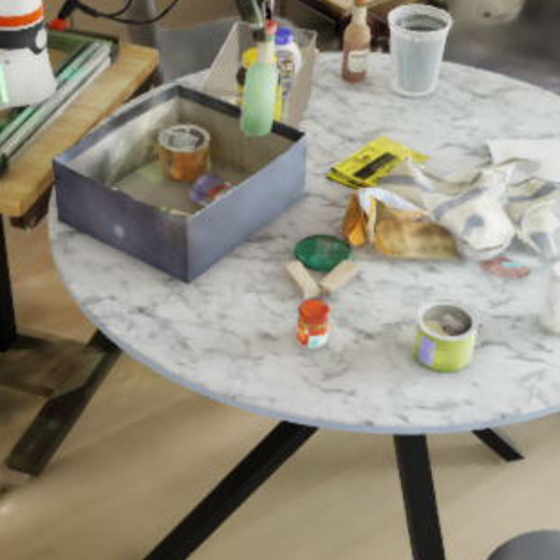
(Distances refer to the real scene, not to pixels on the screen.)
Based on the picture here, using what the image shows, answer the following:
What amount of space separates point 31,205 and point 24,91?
24.8 cm

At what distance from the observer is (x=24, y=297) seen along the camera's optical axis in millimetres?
3003

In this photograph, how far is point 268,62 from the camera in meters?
1.88

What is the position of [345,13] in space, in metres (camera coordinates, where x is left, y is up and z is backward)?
(-0.189, 0.767, -3.601)

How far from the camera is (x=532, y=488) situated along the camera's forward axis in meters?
2.56

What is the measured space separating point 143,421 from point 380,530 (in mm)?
570

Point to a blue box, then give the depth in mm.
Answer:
(120,168), 2054 mm

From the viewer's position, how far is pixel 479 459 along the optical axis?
2.62 m

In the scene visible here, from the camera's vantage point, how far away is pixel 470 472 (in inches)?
102.15

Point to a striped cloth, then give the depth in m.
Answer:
(521, 214), 1.958 m

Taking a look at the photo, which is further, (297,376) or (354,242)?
(354,242)

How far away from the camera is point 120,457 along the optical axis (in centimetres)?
258.9

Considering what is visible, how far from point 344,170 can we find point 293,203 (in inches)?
5.21

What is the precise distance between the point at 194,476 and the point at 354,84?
85.9cm

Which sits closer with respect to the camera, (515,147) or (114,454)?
(515,147)

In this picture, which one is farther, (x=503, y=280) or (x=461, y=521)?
(x=461, y=521)

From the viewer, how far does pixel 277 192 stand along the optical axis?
196.1cm

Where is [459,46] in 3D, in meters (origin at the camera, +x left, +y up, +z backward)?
(-0.447, 0.582, -3.122)

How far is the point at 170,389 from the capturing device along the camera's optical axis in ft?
9.06

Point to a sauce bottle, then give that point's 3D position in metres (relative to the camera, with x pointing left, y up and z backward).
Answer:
[356,69], at (-0.143, 0.393, -2.338)

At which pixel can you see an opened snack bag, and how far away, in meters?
(376, 217), 1.937 meters
